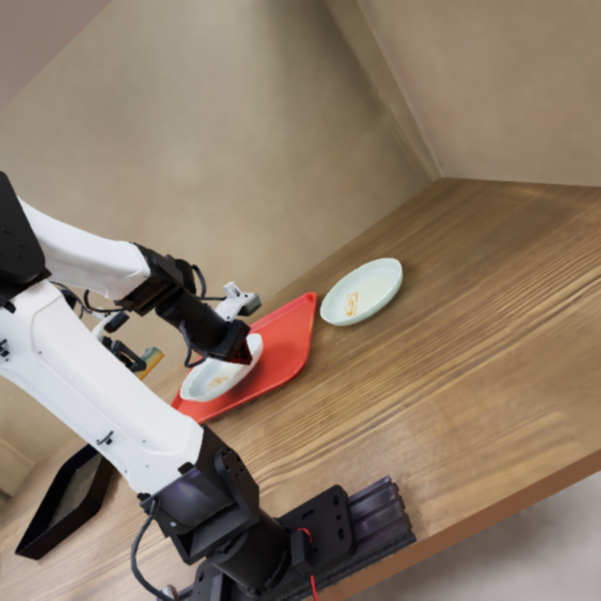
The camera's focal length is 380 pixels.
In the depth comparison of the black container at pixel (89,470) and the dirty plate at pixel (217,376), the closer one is the dirty plate.
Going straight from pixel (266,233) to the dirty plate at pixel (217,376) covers 42.5 cm.
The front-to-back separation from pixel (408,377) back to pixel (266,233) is 52.8 cm.
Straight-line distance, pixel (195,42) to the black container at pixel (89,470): 103.9 cm.
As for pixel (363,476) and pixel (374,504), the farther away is pixel (363,476).
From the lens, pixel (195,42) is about 85.7 cm away.
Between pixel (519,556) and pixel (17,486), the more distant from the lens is pixel (17,486).
